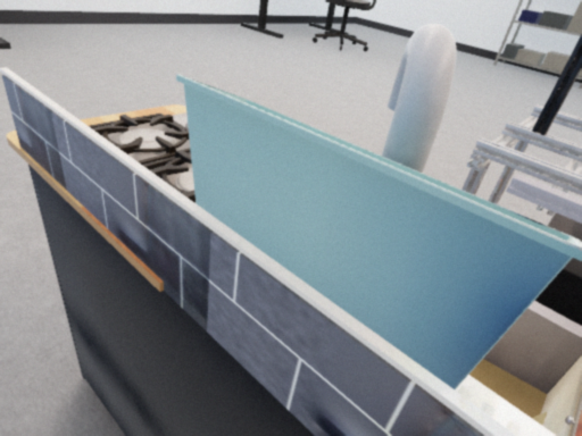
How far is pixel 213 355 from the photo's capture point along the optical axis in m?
0.349

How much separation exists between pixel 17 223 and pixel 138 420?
0.864 meters

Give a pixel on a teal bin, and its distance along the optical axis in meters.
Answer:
[307,191], 0.200 meters

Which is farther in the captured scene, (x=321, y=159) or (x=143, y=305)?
(x=143, y=305)

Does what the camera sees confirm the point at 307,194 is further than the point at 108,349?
No

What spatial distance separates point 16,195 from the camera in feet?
4.225

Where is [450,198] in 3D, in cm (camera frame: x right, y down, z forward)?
(6.0, -0.7, 14.6)

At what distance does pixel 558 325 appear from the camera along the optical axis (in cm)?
39.7

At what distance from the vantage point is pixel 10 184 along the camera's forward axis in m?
1.336

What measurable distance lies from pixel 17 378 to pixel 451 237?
3.082 ft

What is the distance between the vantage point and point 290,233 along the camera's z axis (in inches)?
8.78

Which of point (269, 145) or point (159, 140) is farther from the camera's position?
point (159, 140)

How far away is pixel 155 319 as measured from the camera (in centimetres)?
41.5

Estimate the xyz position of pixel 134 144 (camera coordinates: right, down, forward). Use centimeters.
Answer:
(-19.9, -9.4, 49.8)

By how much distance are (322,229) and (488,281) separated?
3.22 inches

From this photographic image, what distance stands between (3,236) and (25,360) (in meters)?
0.469

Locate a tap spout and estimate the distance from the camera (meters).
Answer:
[422,83], 0.207 meters

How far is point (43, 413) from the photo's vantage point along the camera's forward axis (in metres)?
0.741

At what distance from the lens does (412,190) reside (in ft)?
0.521
